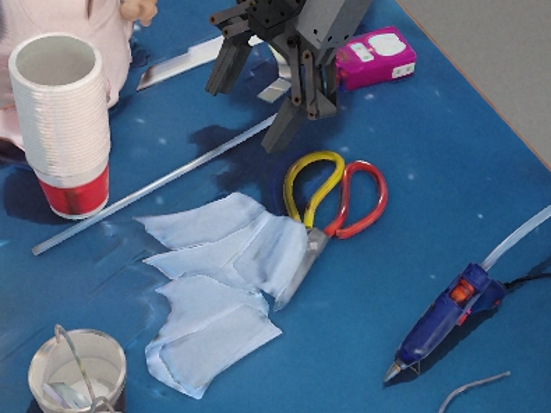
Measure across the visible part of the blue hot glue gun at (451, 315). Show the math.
True size ≈ 10.7 cm
Edge pixels: (401, 369), (489, 277)
Size in pixels = √((489 − 401)² + (369 − 277)²) = 127 px
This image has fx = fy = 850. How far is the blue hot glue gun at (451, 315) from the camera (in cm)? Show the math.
Distance = focal length × true size ÷ size in pixels = 850 × 10.7 ÷ 127 = 71.6 cm
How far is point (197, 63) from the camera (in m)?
0.971
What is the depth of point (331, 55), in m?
0.722
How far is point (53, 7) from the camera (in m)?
0.789
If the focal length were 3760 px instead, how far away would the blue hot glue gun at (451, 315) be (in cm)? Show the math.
Distance = focal length × true size ÷ size in pixels = 3760 × 10.7 ÷ 127 = 316.8 cm
